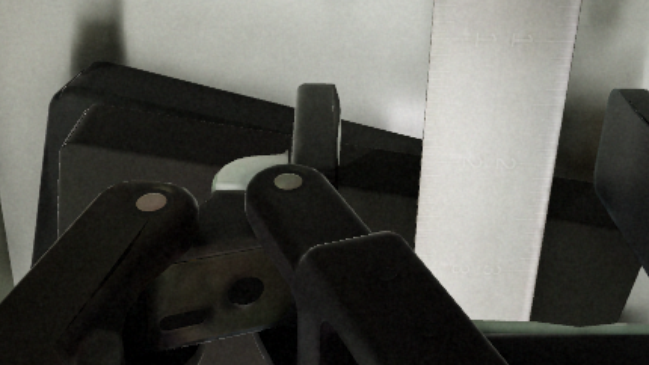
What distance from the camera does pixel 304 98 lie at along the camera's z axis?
0.149 m

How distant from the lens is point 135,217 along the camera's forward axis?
0.354 feet

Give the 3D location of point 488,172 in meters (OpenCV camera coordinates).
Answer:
(0.032, -0.002, 0.167)

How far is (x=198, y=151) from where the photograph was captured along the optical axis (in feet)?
0.570

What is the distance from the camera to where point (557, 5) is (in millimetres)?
150

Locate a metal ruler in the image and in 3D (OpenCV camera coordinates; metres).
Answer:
(485, 136), at (0.031, -0.009, 0.163)

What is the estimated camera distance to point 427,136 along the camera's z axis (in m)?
0.163

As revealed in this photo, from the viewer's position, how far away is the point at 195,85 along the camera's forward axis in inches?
8.01

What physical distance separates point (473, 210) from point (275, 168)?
6.4 centimetres

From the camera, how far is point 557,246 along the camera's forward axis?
0.177 metres

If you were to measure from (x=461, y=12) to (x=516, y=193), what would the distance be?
40 millimetres

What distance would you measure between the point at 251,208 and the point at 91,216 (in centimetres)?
2.1

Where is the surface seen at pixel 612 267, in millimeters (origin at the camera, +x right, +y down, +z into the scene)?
(60, 18, 180)

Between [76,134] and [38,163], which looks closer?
[76,134]

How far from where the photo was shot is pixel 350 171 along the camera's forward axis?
0.582 ft

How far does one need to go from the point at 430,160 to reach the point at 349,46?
0.150 feet
